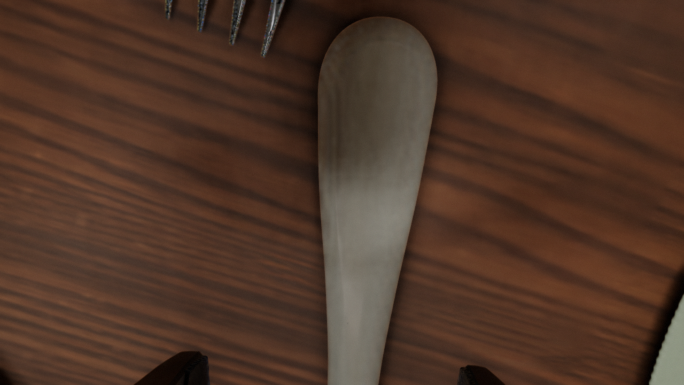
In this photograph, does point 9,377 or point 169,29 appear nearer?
point 169,29

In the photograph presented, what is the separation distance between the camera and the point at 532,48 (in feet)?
0.337

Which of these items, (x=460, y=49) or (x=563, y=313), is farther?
(x=563, y=313)

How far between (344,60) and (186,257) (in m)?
0.058

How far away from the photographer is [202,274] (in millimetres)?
123

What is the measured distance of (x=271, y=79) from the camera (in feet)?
0.348

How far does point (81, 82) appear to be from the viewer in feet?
0.351

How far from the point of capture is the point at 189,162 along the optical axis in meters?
0.113

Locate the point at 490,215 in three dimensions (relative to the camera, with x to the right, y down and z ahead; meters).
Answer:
(0.032, 0.005, 0.116)

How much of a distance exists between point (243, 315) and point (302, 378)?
0.076 ft

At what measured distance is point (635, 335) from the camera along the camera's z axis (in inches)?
4.98

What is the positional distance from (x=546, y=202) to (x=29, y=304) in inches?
4.78

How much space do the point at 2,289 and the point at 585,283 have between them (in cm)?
13.5

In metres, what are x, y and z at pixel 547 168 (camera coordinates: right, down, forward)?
(0.043, -0.005, 0.112)

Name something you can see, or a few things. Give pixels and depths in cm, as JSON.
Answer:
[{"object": "light grey knife", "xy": [375, 156], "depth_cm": 10.1}, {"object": "silver fork", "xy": [278, 7], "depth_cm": 9.5}]

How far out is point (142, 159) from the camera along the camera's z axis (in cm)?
11.3

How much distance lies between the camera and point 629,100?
106 millimetres
